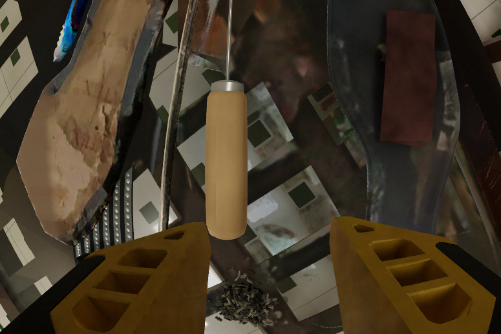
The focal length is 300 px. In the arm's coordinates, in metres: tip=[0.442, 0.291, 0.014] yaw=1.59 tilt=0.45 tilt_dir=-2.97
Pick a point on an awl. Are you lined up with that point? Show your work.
Awl: pixel (217, 182)
Going straight down, the gripper lands at: (277, 184)
Offset right in the image: about -0.029 m
Offset up in the image: about 0.007 m
Image right, in the arm's axes = (cos(yaw), sin(yaw)) = (cos(1.59), sin(1.59)) = (-0.019, 1.000)
Image up, in the arm's axes = (-sin(yaw), cos(yaw)) = (-1.000, -0.019)
Move = offset right * image right + offset up * image up = -0.029 * (-0.019, 1.000) + 0.007 * (-1.000, -0.019) = (-0.006, -0.029) m
Goal = tip + move = (0.442, 0.291) + (-0.006, -0.029) = (0.436, 0.262) m
Distance to move = sqrt((-0.006)^2 + (-0.029)^2) = 0.030 m
Lined up (within 0.02 m)? 0.030 >= 0.02, so no
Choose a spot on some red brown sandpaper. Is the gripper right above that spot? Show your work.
Red brown sandpaper: pixel (399, 118)
Going straight down, the gripper lands at: (277, 184)
Offset right in the image: about 0.069 m
Offset up in the image: about 0.035 m
Image right, in the arm's axes = (cos(yaw), sin(yaw)) = (cos(1.59), sin(1.59)) = (-0.019, 1.000)
Image up, in the arm's axes = (-sin(yaw), cos(yaw)) = (-1.000, -0.019)
Move = offset right * image right + offset up * image up = 0.069 * (-0.019, 1.000) + 0.035 * (-1.000, -0.019) = (-0.036, 0.068) m
Goal = tip + move = (0.442, 0.291) + (-0.036, 0.068) = (0.406, 0.359) m
Distance to move = sqrt((-0.036)^2 + 0.068^2) = 0.077 m
Lined up (within 0.02 m)? 0.077 >= 0.02, so no
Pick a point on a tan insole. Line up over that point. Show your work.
Tan insole: pixel (73, 159)
Going straight down, the gripper lands at: (277, 184)
Offset right in the image: about -0.129 m
Offset up in the image: about 0.018 m
Image right, in the arm's axes = (cos(yaw), sin(yaw)) = (cos(1.59), sin(1.59)) = (-0.019, 1.000)
Image up, in the arm's axes = (-sin(yaw), cos(yaw)) = (-1.000, -0.019)
Move = offset right * image right + offset up * image up = -0.129 * (-0.019, 1.000) + 0.018 * (-1.000, -0.019) = (-0.016, -0.129) m
Goal = tip + move = (0.442, 0.291) + (-0.016, -0.129) = (0.426, 0.162) m
Distance to move = sqrt((-0.016)^2 + (-0.129)^2) = 0.130 m
Already lined up (within 0.02 m)? 0.130 >= 0.02, so no
